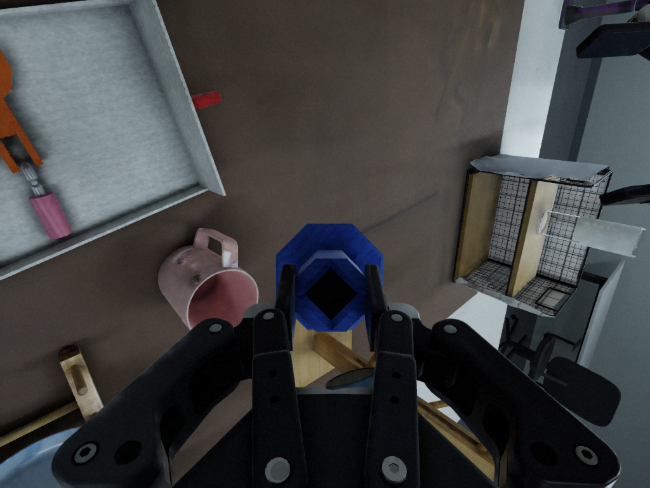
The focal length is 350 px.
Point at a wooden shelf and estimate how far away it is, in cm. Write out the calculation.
Pixel: (516, 272)
Edges: (500, 301), (544, 158)
Span in the image = √((544 − 500)² + (301 − 158)²) = 150 px
Physical span ≈ 35.0 cm
Depth = focal length × physical span ÷ span in the image = 350 × 35.0 ÷ 150 = 81.7 cm
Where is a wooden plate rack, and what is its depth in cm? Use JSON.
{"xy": [73, 373], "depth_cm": 34.4}
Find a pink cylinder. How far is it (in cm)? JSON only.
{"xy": [51, 212], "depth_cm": 30.4}
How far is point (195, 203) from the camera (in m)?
0.411
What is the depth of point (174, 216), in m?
0.400
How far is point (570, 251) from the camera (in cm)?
88.1
